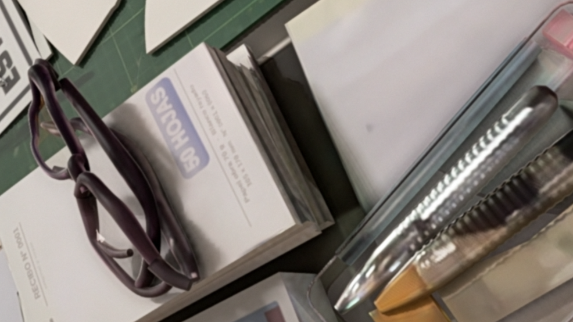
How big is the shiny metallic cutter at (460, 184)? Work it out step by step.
Real span ≈ 13.7 cm
Opposite edges: (338, 311), (552, 90)
Span in the image = √((552 - 338)² + (311 - 90)²) = 308 px
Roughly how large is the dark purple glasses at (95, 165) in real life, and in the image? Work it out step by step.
Real span ≈ 12.8 cm
Opposite edges: (31, 65), (173, 286)
Span in the image = √((173 - 31)² + (286 - 65)²) = 263 px
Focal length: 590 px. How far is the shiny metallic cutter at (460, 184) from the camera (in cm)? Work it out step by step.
Distance = focal length × real span / span in the image = 590 × 13.7 / 308 = 26.2 cm
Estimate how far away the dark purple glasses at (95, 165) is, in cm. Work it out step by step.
Distance = focal length × real span / span in the image = 590 × 12.8 / 263 = 28.7 cm
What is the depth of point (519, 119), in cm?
25.3
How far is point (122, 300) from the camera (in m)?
0.298
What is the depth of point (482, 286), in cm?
26.1
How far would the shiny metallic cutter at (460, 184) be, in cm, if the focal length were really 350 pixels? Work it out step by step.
Distance = focal length × real span / span in the image = 350 × 13.7 / 308 = 15.6 cm
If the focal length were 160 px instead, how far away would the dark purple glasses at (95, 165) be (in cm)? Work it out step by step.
Distance = focal length × real span / span in the image = 160 × 12.8 / 263 = 7.8 cm
